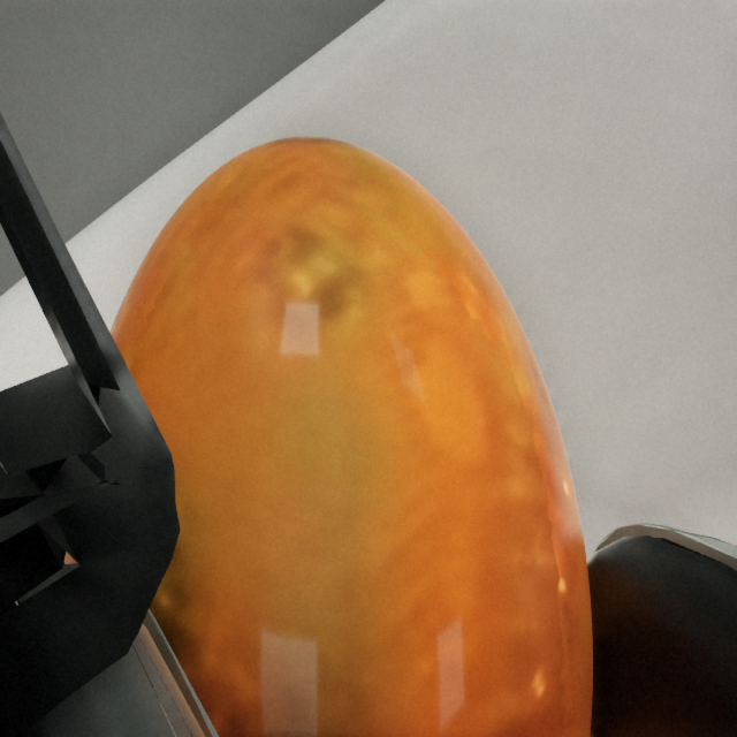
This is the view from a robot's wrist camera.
Looking through the camera, the spot at (681, 661) is about 7.3 centimeters away.
Comparing the spot at (457, 623) with the spot at (658, 263), the nearer to the camera is the spot at (457, 623).
Depth-wise, of the spot at (699, 460) and the spot at (373, 699), the nearer is the spot at (373, 699).
Relative to the spot at (614, 92), the spot at (88, 203) is further back by 9.1 centimeters.
The spot at (88, 203) and the spot at (658, 263) are 16.1 centimeters apart.
As the crow flies, the spot at (373, 699) to the spot at (614, 92) is 10.4 centimeters.
